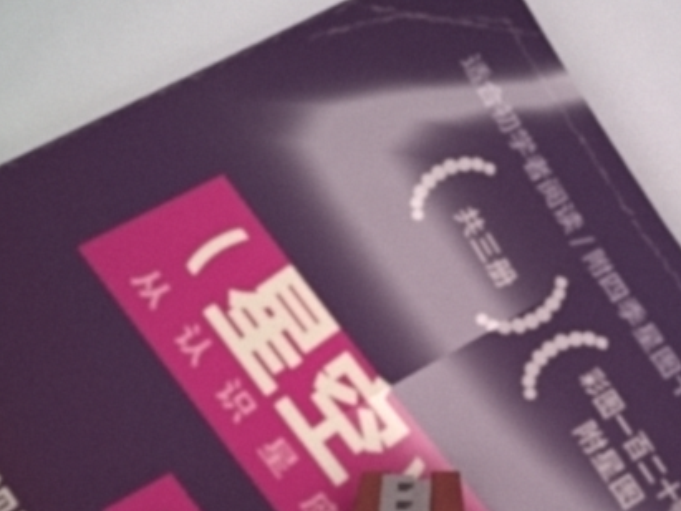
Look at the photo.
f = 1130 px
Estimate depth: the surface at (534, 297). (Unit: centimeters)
17.0 cm
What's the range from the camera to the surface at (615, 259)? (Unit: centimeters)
17.3 cm
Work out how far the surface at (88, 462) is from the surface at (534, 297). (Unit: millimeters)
69 mm
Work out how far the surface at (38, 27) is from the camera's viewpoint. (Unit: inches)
8.7 in
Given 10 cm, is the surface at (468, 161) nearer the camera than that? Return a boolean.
False
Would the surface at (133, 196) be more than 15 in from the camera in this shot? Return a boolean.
False
